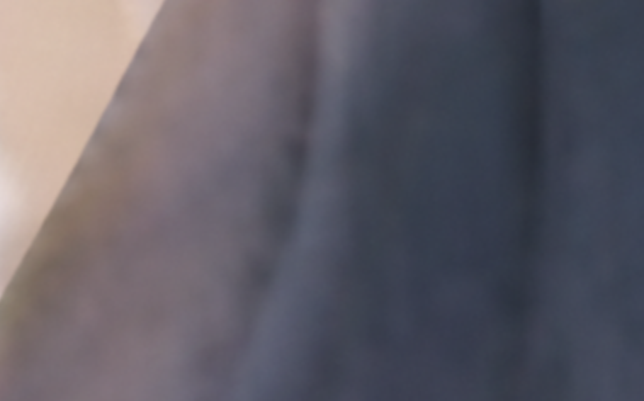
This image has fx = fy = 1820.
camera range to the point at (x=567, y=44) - 77 mm
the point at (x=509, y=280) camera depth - 77 mm
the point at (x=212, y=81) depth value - 86 mm
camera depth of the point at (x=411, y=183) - 79 mm
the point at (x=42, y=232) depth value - 89 mm
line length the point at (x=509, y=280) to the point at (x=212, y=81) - 18 mm
